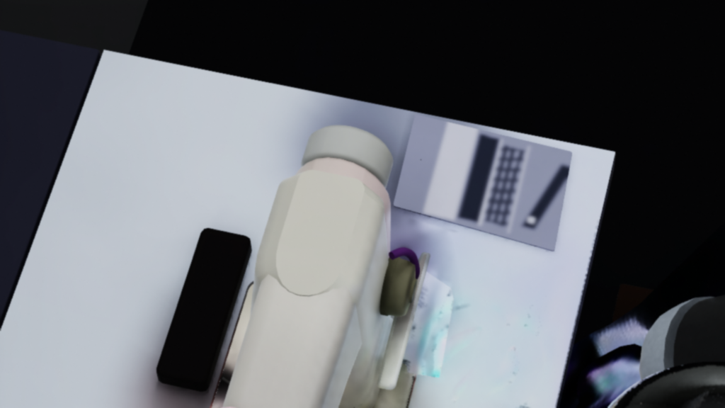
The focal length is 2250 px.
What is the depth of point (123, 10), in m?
3.28
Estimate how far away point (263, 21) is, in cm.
326.1
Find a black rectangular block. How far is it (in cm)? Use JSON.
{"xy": [228, 258], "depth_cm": 219.7}
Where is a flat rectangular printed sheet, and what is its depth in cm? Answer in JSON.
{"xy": [434, 183], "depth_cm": 225.8}
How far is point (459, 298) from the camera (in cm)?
219.6
